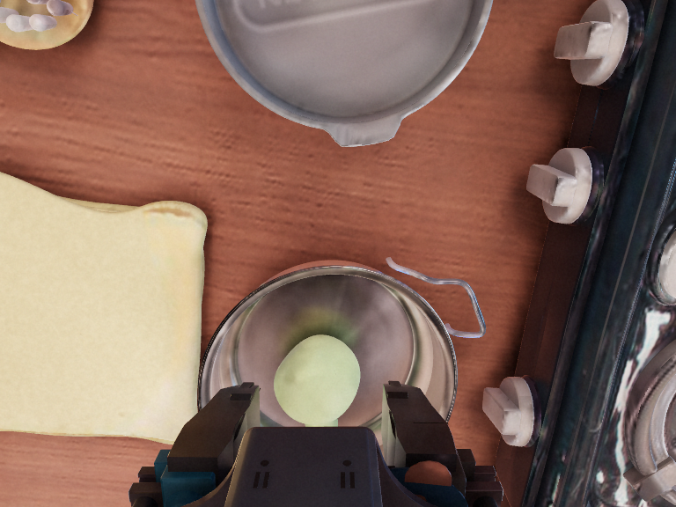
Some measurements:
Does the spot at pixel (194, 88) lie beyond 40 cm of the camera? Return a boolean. False
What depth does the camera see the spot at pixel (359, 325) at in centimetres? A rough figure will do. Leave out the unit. 22
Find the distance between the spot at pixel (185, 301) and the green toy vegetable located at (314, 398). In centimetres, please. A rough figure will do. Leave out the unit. 6
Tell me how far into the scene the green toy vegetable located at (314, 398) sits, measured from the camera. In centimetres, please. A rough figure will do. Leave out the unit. 19
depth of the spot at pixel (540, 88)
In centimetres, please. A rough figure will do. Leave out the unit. 20
